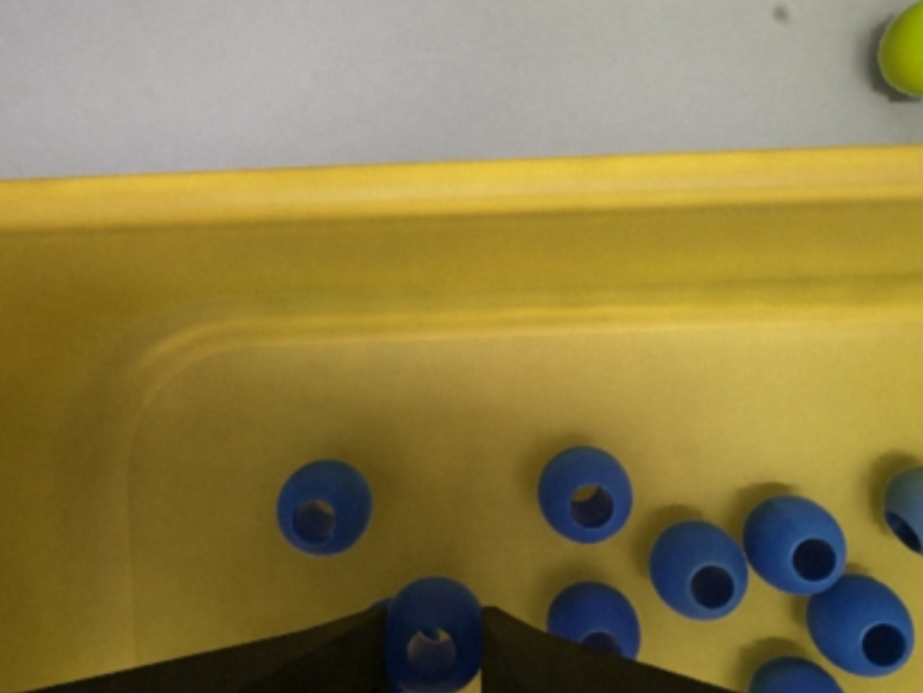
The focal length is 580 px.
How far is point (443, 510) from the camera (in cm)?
12.4
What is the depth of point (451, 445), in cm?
12.4
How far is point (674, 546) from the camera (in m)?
0.112
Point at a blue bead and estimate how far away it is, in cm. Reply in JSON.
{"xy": [696, 566], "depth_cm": 10.8}
